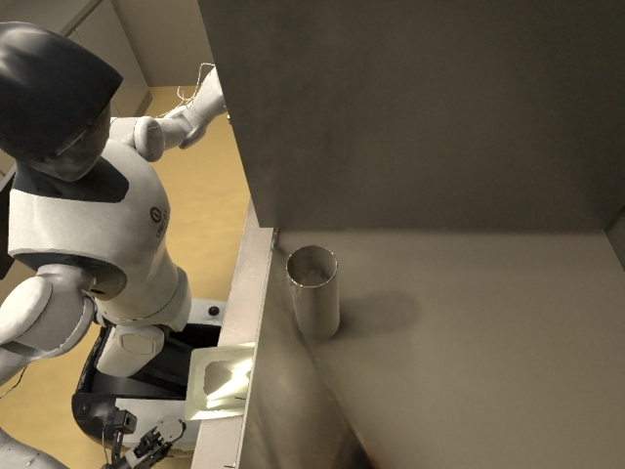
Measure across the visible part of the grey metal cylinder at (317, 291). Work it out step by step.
Real span ≈ 4.6 cm
Endpoints: (291, 293), (338, 291)
Span in the image = √((338 − 291)² + (293 − 291)²) = 47 px
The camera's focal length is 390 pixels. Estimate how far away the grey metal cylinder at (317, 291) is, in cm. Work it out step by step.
Depth = focal length × real span ÷ span in the image = 390 × 4.6 ÷ 47 = 38.2 cm
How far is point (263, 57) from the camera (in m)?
0.339
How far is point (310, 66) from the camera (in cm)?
34.3
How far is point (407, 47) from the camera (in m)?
0.325
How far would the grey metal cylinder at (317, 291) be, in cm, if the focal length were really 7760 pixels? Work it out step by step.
Depth = focal length × real span ÷ span in the image = 7760 × 4.6 ÷ 47 = 759.5 cm
